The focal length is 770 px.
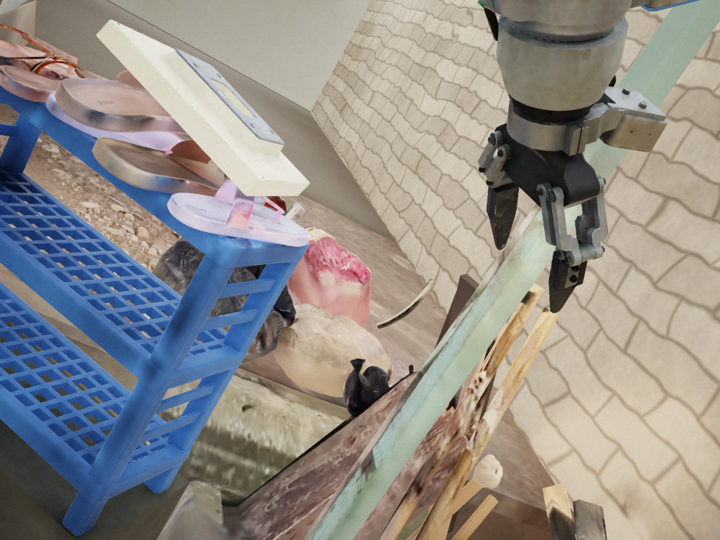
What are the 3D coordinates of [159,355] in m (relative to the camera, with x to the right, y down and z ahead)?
(-0.188, 0.080, 0.728)

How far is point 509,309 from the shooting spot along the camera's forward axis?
793 millimetres

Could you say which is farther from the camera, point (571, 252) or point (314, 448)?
point (314, 448)

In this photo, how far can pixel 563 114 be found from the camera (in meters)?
0.479

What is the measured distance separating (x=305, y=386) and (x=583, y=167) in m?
0.895

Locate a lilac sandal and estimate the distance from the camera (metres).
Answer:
(261, 222), 0.768 metres

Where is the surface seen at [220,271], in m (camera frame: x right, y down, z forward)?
(-0.126, 0.002, 0.700)

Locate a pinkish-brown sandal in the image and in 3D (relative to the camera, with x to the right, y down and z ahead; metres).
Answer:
[30,91], at (-0.319, -0.173, 0.750)

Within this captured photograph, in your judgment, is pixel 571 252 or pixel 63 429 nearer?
pixel 571 252

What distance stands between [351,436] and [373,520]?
0.487ft

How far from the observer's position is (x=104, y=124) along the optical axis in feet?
2.343

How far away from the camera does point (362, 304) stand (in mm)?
1394

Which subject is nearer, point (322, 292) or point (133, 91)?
point (133, 91)

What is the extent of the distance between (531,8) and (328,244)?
86.7 centimetres

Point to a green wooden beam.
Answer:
[380,466]

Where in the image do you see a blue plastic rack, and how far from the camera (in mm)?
(39, 427), 792 mm

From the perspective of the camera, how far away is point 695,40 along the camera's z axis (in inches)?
29.31

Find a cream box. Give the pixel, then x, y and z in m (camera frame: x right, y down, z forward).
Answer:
[209,125], at (-0.133, -0.128, 0.686)

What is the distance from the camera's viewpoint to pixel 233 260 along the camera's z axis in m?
0.702

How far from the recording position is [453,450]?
107.8cm

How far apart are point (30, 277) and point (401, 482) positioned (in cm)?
57.8

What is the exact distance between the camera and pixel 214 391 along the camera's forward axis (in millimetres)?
865
